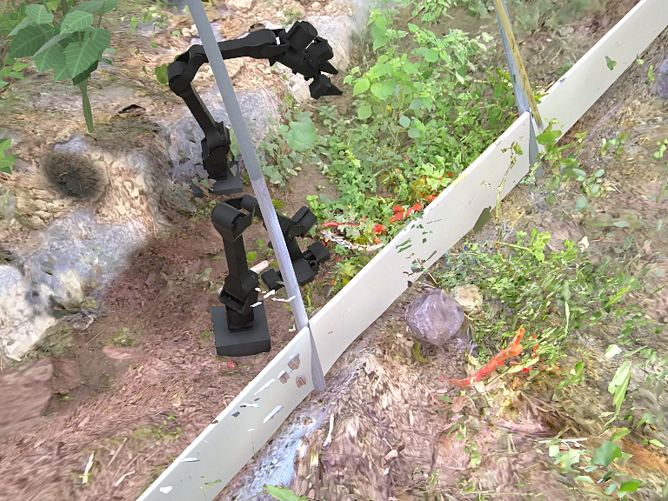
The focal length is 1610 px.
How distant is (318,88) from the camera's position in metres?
4.280

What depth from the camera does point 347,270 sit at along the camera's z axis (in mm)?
4263

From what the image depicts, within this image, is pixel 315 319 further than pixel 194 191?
No

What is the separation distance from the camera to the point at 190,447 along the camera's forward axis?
3.647 metres

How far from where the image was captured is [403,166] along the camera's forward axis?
14.742 feet

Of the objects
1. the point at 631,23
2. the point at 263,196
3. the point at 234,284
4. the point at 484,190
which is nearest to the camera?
the point at 263,196

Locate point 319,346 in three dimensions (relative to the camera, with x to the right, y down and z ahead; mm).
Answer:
(-35, 237, 3973)

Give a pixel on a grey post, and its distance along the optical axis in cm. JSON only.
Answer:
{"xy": [290, 272], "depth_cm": 381.8}

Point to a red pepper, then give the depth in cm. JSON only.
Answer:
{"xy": [493, 363], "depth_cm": 405.0}

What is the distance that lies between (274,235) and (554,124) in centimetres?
120.5

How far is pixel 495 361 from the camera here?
4048 mm

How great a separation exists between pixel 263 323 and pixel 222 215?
1.341ft

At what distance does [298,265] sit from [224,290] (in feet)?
0.696

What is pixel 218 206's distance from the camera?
3.877m

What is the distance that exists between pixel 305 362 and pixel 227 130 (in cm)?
84.4

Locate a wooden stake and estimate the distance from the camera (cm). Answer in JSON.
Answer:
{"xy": [536, 112], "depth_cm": 444.4}

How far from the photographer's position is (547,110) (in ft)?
14.912

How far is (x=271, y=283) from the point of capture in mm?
4198

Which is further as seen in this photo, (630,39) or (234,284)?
(630,39)

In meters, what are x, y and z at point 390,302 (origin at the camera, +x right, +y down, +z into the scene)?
(0.146, 0.135, 4.198)
